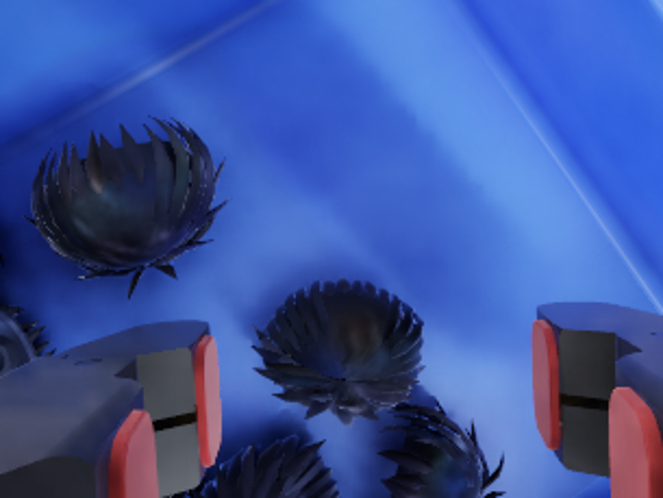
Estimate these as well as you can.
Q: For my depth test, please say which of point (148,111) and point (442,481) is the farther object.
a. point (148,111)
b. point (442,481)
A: a. point (148,111)
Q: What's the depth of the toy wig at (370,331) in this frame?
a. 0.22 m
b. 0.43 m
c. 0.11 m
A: a. 0.22 m
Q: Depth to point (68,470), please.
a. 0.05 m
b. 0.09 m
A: b. 0.09 m
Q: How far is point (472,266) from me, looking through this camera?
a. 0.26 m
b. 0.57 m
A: a. 0.26 m
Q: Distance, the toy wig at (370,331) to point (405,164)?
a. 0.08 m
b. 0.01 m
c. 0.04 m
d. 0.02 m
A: a. 0.08 m
